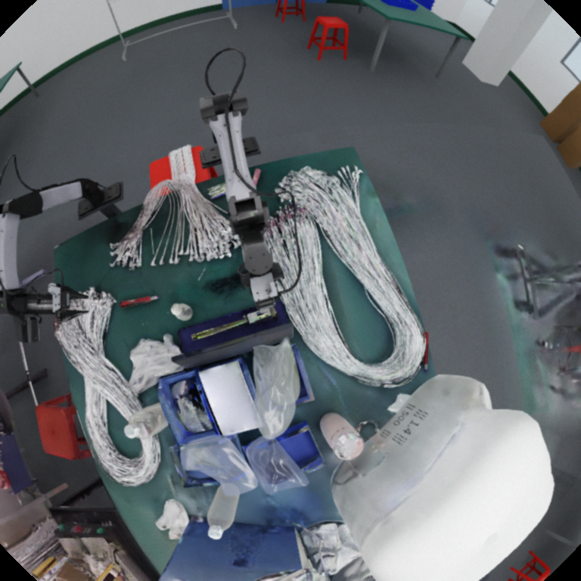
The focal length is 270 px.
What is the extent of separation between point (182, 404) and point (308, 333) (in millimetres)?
390

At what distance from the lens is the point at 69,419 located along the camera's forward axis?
85.9 cm

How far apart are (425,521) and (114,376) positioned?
81.8 centimetres

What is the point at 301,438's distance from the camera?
2.148ft

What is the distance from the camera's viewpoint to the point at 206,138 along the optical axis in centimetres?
172.6

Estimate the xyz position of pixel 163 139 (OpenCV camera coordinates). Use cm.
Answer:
(-101.2, -120.5, 171.6)

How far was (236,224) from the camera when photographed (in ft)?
1.737

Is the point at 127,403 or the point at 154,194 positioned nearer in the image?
the point at 127,403

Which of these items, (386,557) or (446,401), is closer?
(386,557)

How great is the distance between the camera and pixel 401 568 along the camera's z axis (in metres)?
0.238

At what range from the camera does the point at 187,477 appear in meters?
0.578

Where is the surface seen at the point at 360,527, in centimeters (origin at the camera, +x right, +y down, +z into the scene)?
(13.4, 45.4, 35.2)

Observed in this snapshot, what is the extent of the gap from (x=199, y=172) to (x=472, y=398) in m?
1.358

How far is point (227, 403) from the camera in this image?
0.593 m

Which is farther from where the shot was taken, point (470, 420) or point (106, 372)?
point (106, 372)

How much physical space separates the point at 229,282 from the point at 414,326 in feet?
1.808

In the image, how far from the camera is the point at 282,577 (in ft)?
1.171
